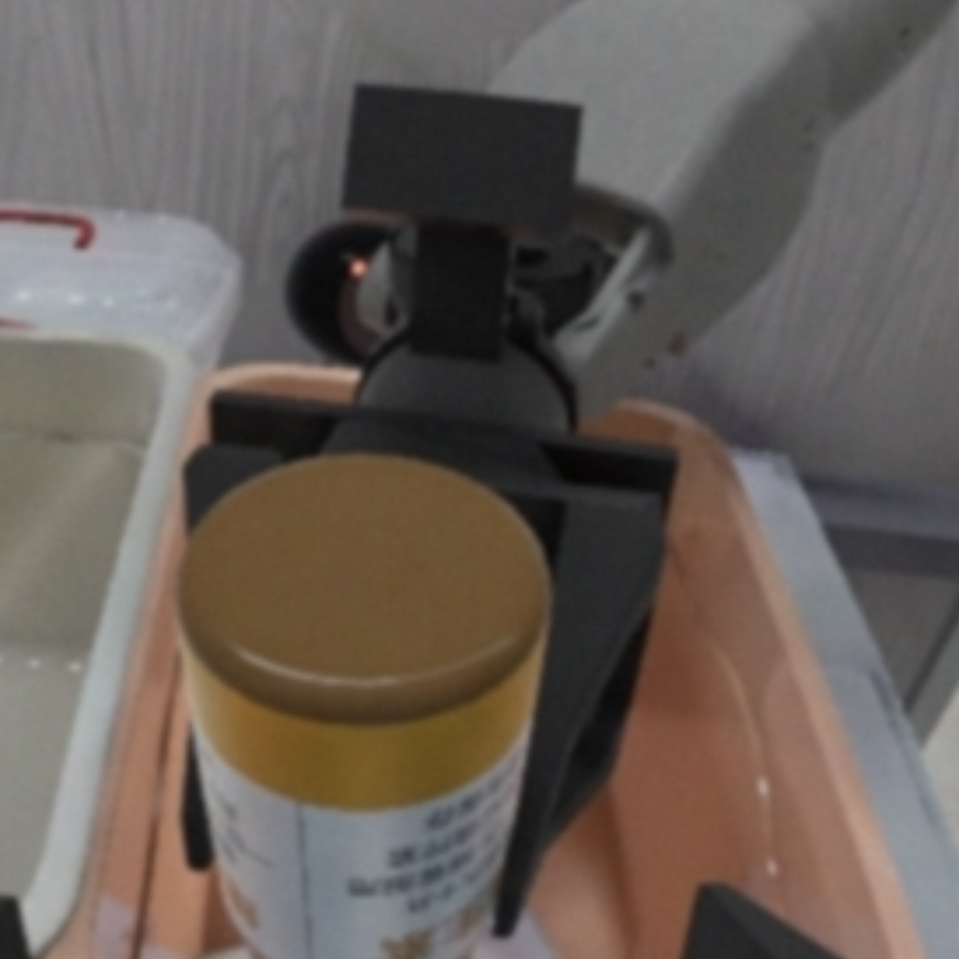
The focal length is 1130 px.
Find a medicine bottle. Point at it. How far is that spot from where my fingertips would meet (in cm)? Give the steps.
Where the fingertips would meet: at (353, 945), depth ~ 11.1 cm
Medicine bottle: at (351, 663), depth ~ 13.4 cm
Forward = object depth - fingertip depth = 13.4 - 11.1 = 2.3 cm
Right of the fingertips ~ -0.1 cm
Down from the fingertips ~ -2.7 cm
Total distance = sqrt(forward**2 + right**2 + down**2) = sqrt(2.3**2 + (-0.1)**2 + (-2.7)**2) = 3.5 cm
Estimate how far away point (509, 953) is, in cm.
43.0
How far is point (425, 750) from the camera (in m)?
0.137
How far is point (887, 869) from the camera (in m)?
0.295
